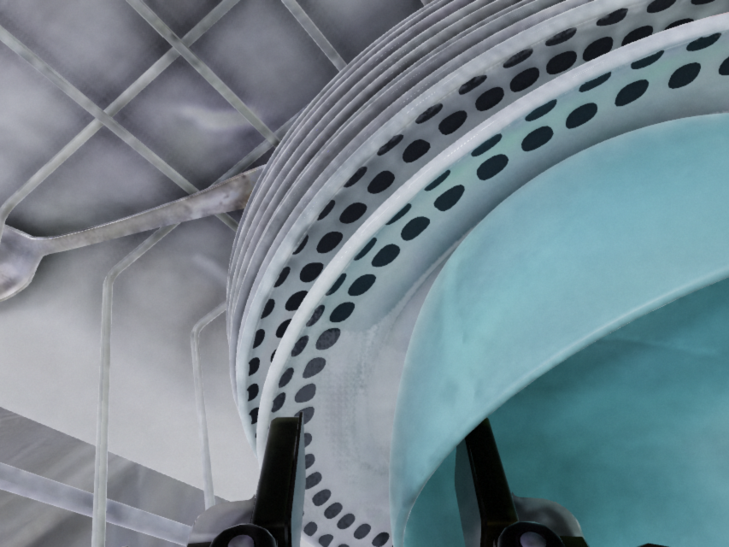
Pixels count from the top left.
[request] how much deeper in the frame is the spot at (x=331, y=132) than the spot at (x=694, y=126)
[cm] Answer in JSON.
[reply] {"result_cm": 4}
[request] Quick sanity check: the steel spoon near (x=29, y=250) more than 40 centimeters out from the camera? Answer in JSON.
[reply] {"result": false}
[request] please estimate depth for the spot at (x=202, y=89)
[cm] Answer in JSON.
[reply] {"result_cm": 23}
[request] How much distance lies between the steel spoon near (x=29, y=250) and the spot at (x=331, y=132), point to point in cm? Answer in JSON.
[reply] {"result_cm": 13}
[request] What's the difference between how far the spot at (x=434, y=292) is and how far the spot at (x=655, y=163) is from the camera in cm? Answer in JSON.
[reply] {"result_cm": 3}
